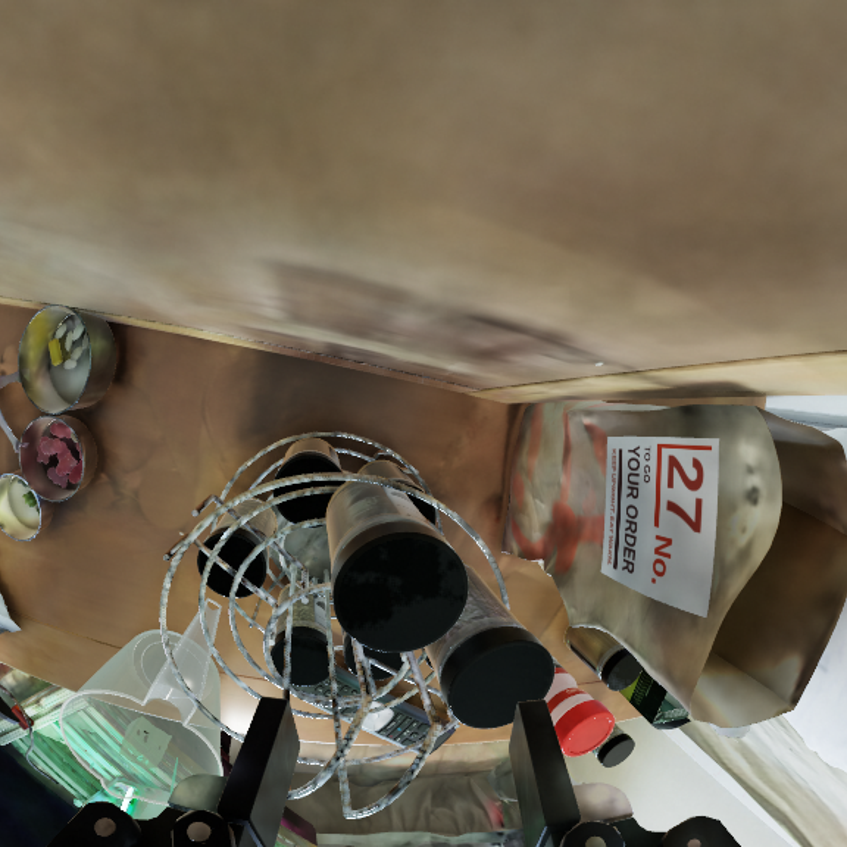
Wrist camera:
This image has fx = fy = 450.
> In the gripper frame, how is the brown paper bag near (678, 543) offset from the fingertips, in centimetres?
10.9 centimetres to the right, 1.8 centimetres up and 6.0 centimetres forward
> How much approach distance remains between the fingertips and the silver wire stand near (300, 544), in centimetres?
24.3 centimetres
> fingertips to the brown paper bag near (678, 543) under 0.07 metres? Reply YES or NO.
NO
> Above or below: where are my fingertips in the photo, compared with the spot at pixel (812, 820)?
above
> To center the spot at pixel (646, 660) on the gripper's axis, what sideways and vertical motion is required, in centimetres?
10.6 centimetres to the right and 4.1 centimetres down
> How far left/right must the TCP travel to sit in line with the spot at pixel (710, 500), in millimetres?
113 millimetres to the right
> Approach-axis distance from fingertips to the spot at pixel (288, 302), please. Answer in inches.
3.7 inches
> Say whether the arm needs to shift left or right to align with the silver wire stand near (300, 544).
left
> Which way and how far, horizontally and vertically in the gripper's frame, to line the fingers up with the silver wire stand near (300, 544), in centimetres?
9.3 centimetres to the left and 7.0 centimetres down
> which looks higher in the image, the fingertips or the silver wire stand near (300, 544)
the silver wire stand near (300, 544)
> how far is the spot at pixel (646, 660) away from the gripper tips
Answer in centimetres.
12.7 centimetres
